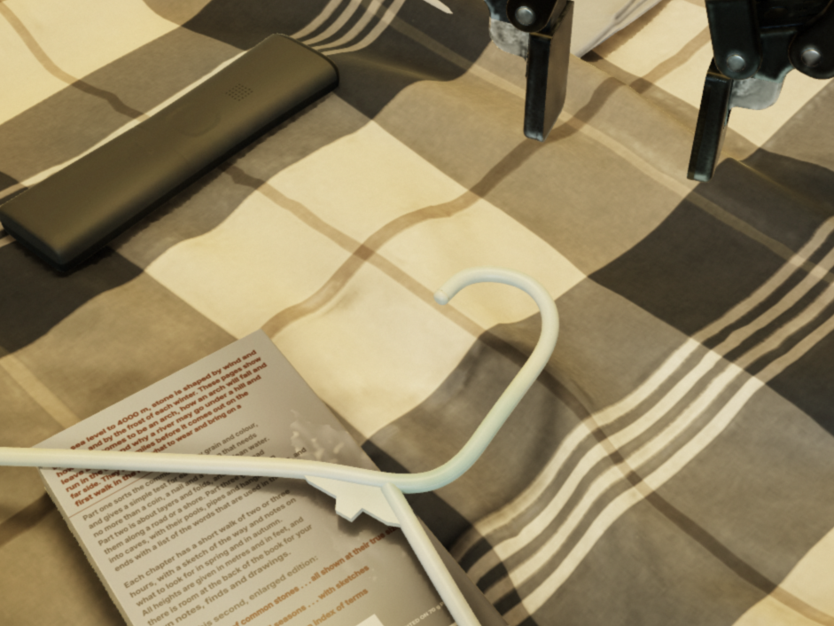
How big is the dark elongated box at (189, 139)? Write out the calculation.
Real size ≈ 18.8 cm
Edges: (23, 245), (325, 55)
Apparent size = √((325 - 23)² + (245 - 55)²) = 357 px
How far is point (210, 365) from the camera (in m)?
0.515
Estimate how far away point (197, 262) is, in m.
0.588
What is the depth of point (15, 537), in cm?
49.1
